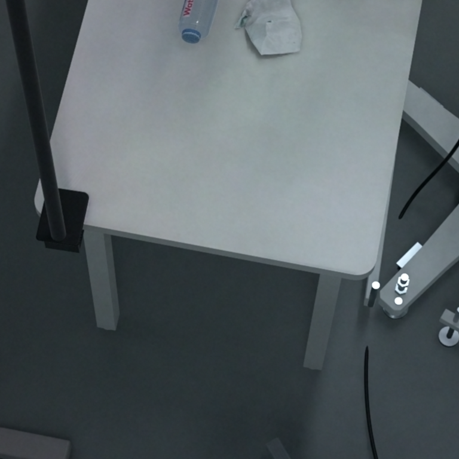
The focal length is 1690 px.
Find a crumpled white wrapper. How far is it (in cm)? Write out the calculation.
Location: (279, 25)
Endpoints: (234, 27), (300, 27)
Apparent span = 300 - 234 = 66 px
Real span ≈ 11.9 cm
Depth = focal length * real span / apparent span = 1690 * 11.9 / 66 = 304.7 cm
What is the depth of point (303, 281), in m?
3.658
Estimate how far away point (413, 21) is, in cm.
306.5
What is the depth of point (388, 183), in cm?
293.3
